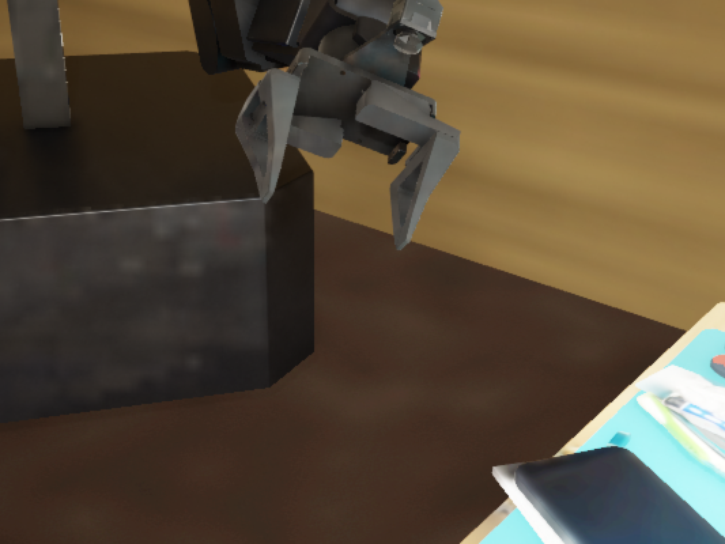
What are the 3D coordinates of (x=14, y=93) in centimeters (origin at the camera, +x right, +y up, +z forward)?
(-42.9, 22.0, 124.8)

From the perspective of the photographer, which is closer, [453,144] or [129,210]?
[453,144]

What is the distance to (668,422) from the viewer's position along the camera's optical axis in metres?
0.60

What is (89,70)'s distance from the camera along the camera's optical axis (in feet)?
4.45

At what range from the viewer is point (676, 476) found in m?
0.56

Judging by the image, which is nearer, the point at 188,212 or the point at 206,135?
the point at 188,212

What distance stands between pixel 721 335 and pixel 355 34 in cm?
33.3

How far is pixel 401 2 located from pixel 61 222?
425 millimetres

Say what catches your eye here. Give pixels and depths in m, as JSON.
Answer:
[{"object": "phone", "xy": [503, 472], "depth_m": 0.558}]

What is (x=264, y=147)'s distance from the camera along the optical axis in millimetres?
664

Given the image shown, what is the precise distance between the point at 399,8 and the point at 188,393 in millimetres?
521

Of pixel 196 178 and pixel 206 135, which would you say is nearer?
pixel 196 178

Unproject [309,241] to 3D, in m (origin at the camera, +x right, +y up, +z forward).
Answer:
(-0.054, 0.031, 1.037)

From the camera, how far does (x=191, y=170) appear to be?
3.296ft

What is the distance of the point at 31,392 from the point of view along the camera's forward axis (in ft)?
3.16

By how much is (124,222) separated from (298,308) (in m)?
0.21

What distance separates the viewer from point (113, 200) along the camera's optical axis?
3.045 feet

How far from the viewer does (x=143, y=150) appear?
1059 mm
